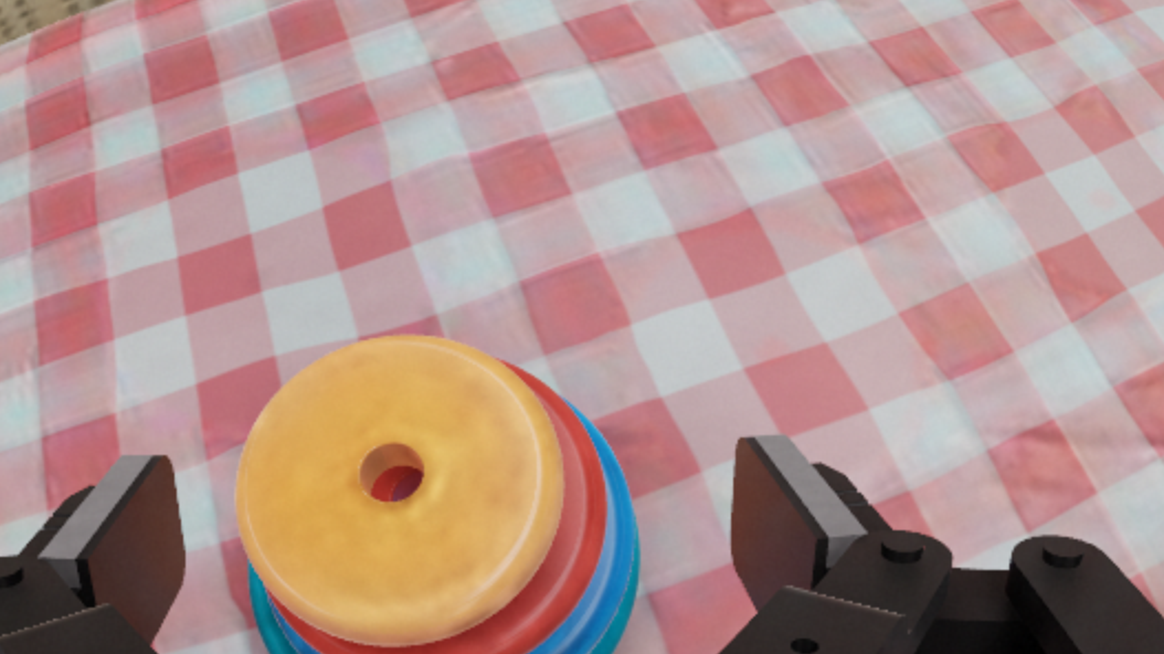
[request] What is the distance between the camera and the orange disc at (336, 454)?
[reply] about 0.26 m
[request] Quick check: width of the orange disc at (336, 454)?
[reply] about 0.09 m
